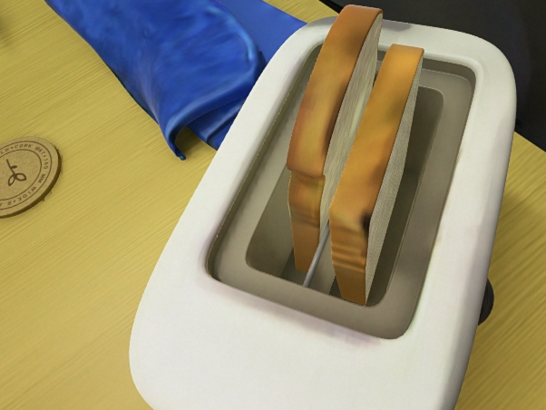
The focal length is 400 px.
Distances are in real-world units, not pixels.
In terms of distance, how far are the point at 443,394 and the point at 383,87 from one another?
0.379 ft

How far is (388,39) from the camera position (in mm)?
218

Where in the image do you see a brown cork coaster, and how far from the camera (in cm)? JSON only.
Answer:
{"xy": [14, 192], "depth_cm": 41.7}

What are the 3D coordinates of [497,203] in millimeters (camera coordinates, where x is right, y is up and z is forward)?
(93, 1, 164)

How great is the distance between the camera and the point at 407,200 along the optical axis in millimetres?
262

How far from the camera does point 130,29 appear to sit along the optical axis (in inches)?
18.45

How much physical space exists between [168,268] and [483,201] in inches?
5.30

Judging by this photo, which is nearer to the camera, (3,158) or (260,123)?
(260,123)

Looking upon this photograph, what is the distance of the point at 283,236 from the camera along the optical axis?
23.1 cm

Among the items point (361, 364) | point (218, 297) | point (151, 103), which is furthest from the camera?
point (151, 103)

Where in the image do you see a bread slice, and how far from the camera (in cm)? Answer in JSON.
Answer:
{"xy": [373, 173], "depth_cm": 14.2}

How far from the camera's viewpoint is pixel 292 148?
147 mm

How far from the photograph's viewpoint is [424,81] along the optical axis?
213mm

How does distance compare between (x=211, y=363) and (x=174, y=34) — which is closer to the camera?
(x=211, y=363)

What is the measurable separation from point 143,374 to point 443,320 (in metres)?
0.113

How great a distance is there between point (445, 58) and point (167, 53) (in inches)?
12.06

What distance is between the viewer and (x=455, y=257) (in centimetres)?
15.3

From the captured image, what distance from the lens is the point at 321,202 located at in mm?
167

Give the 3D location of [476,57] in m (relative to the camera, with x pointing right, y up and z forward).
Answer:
(0.102, 0.074, 0.202)
